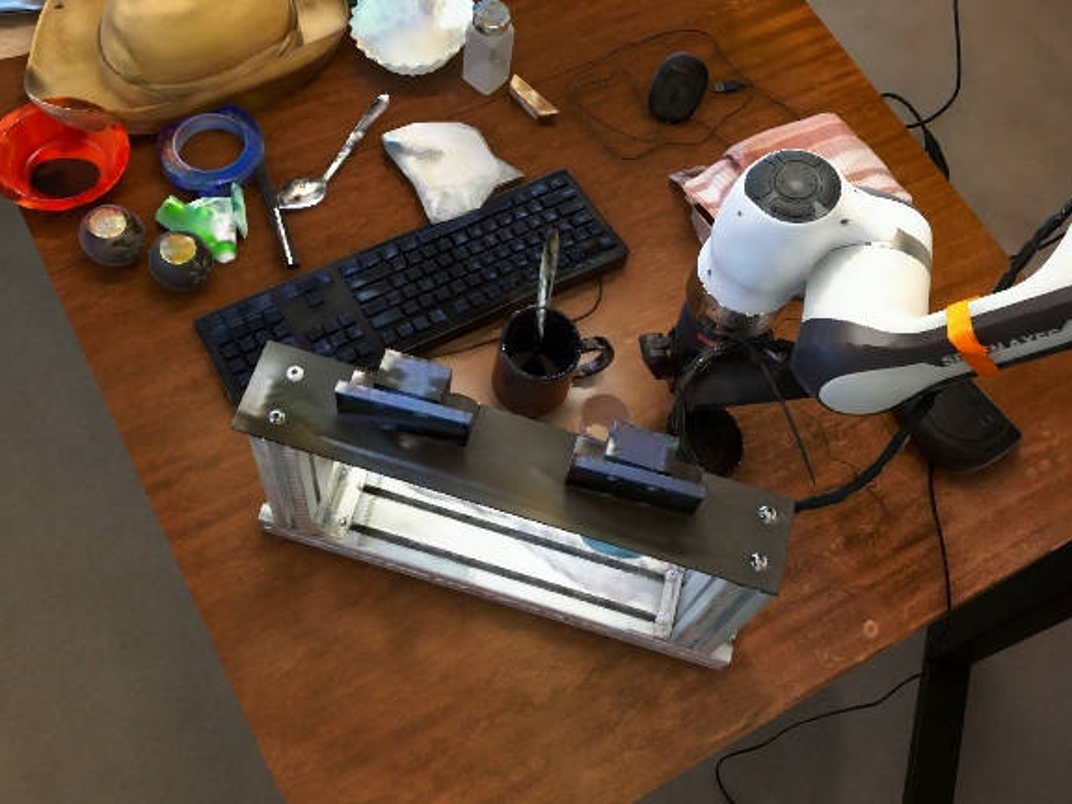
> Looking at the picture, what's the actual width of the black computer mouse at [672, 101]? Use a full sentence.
The span of the black computer mouse at [672, 101] from edge to edge is 7 centimeters.
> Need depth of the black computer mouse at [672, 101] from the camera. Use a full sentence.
The range from the camera to the black computer mouse at [672, 101] is 135 centimeters.
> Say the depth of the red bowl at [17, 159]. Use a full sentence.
The distance between the lens and the red bowl at [17, 159] is 123 centimeters.
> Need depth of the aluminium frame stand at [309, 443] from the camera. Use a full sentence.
Relative to the camera, the aluminium frame stand at [309, 443] sits at a depth of 87 centimeters.
